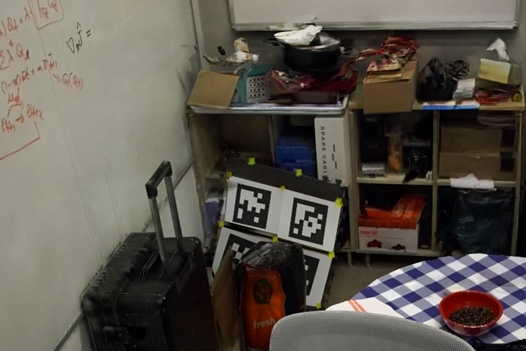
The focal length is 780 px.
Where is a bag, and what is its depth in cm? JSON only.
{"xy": [282, 264], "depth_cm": 303.9}
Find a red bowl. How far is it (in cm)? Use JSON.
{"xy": [451, 302], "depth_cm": 209.5}
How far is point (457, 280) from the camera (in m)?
2.244
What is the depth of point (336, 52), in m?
3.303
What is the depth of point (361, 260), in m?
3.709
